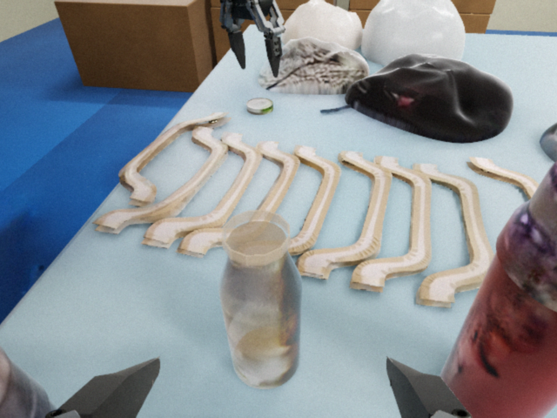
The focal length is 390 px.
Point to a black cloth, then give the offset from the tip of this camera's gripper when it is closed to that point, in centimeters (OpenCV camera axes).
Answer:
(434,84), offset (28.4, -29.4, 50.0)

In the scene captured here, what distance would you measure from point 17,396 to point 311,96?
743mm

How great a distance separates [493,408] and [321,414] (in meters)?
0.132

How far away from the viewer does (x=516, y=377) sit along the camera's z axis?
9.28 inches

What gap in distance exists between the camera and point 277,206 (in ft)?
1.728

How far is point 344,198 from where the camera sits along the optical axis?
547mm

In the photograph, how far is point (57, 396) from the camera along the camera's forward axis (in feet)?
1.126

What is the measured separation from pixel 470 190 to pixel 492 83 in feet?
1.013

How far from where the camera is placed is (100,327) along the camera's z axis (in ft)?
1.297

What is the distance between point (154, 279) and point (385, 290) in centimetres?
25.8

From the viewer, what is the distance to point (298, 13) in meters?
1.084

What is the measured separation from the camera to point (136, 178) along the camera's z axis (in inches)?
22.63

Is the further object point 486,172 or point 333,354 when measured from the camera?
point 486,172

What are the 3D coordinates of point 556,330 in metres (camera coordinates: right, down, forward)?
(0.148, 0.065, 0.201)

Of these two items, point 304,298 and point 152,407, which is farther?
point 304,298

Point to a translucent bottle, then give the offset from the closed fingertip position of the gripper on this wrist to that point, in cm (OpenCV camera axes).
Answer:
(257, 301), offset (-1.2, -0.5, 8.1)

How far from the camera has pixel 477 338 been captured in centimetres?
25.4

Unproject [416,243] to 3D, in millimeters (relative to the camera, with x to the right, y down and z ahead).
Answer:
(168, 42, 465)

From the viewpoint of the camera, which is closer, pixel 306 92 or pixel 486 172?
pixel 486 172
